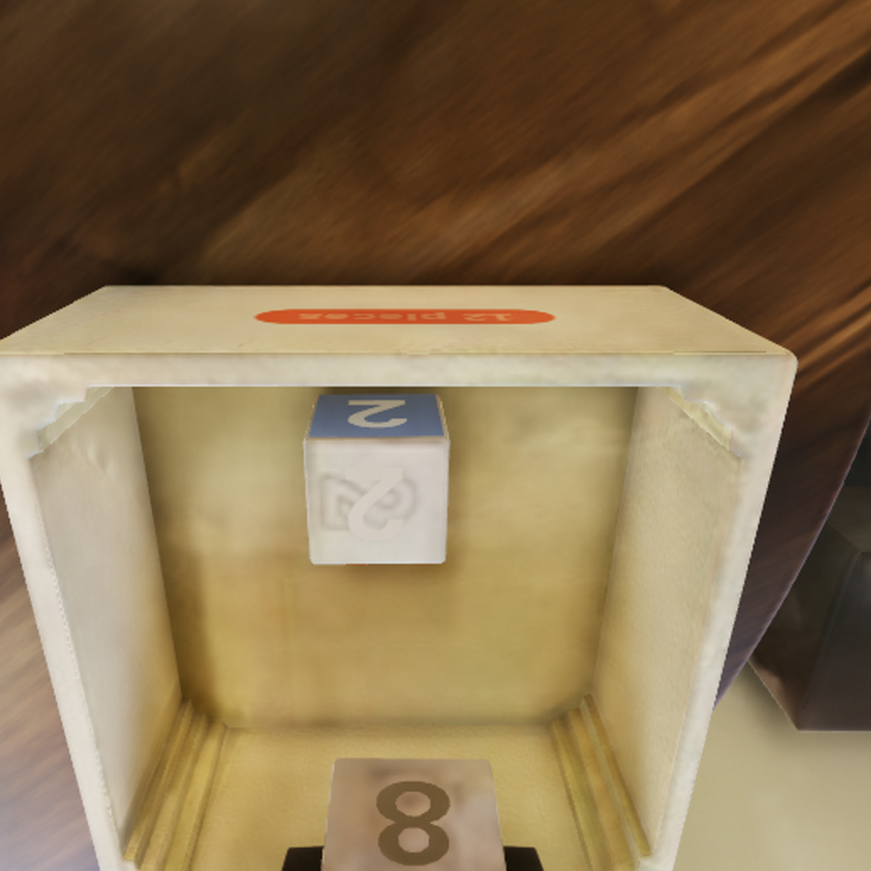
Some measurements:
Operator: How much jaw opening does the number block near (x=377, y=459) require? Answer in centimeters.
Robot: 2.9 cm.
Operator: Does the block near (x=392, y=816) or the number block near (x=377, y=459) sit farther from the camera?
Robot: The number block.
